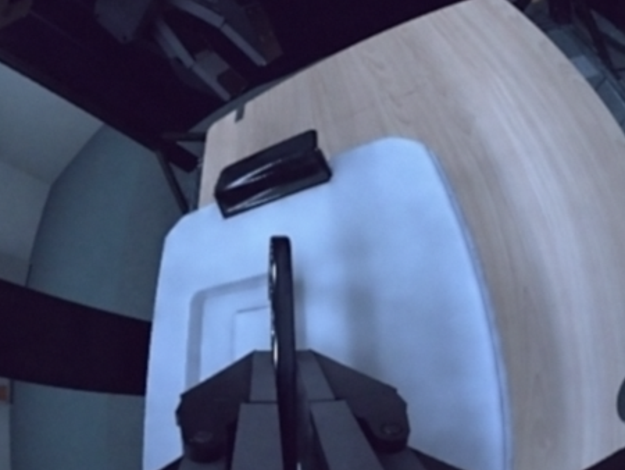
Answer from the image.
Please report the distance between the lens and the spot at pixel (329,42). No need to be exact.
around 139 cm
Please report the distance between the lens and the spot at pixel (114,116). No need to be exact.
around 119 cm
Please report the distance between the lens and the spot at pixel (34,337). No need to be exact.
around 32 cm
Please report the distance between the lens and the spot at pixel (604,185). No need to be exact.
around 22 cm
Please report the distance between the lens and the spot at pixel (217,113). No need to be exact.
around 180 cm
